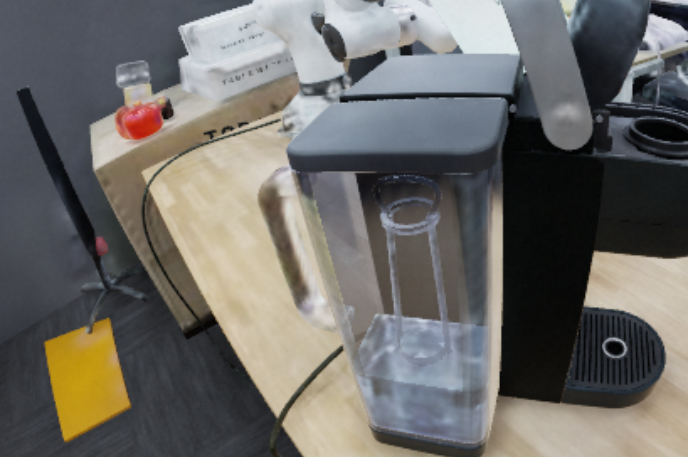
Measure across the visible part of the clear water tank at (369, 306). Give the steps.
True size ≈ 16.0 cm
Opposite edges: (297, 310), (502, 299)
Apparent size = √((502 - 297)² + (310 - 299)²) = 205 px
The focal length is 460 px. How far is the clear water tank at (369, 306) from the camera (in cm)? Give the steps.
Distance = focal length × true size / apparent size = 460 × 16.0 / 205 = 35.9 cm
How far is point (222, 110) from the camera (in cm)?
133.0
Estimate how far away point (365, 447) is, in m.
0.432
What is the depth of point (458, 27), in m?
0.460
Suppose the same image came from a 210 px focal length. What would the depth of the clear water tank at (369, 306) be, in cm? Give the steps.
Distance = focal length × true size / apparent size = 210 × 16.0 / 205 = 16.4 cm
